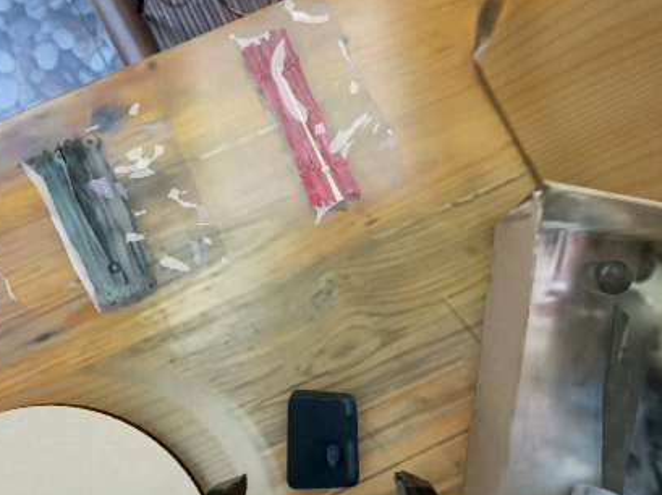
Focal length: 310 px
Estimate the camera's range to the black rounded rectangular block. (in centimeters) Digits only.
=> 20.0
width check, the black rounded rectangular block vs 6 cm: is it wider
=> no
